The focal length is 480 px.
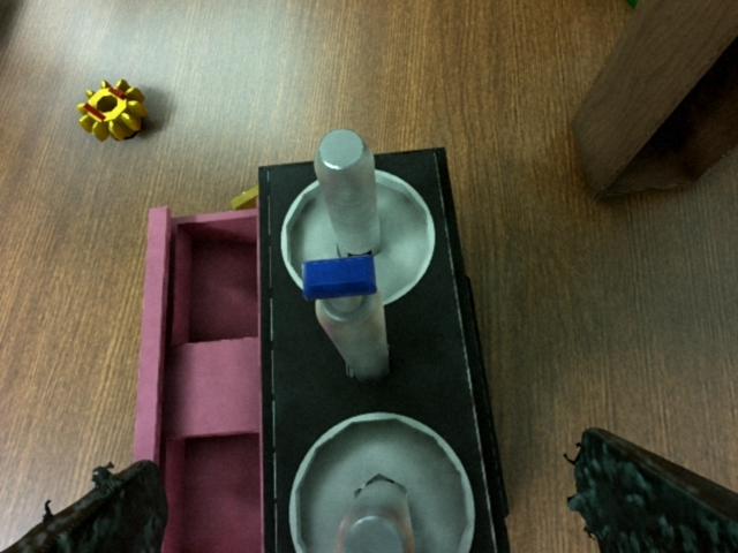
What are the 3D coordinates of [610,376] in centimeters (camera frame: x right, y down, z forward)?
(11.9, 4.9, 23.4)

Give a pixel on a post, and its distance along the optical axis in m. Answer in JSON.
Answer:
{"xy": [356, 310], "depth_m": 0.065}

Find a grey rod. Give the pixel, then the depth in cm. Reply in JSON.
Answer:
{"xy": [359, 194], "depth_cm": 9.6}

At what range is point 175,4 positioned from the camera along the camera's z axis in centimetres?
32.8

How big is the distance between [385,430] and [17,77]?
13.86 inches

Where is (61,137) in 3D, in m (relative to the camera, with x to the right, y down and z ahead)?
(-0.193, -0.087, 0.298)

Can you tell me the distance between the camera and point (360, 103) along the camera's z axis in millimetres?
294

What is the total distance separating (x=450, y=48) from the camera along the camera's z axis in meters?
0.304

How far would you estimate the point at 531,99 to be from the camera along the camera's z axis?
0.945 ft

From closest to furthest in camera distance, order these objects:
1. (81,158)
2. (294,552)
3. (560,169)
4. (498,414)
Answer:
(294,552) < (498,414) < (560,169) < (81,158)

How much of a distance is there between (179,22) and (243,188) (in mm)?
140

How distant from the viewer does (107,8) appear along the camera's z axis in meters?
0.330

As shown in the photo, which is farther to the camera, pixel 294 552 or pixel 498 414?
pixel 498 414

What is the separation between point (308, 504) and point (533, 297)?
0.174 metres

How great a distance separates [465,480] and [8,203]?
309 millimetres

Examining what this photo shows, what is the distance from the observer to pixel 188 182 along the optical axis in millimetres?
282

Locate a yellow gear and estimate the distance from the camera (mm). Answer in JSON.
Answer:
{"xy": [120, 100], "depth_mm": 279}

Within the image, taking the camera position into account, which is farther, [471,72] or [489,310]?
[471,72]

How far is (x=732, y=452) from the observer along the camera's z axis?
0.724ft

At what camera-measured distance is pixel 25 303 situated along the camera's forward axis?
263mm
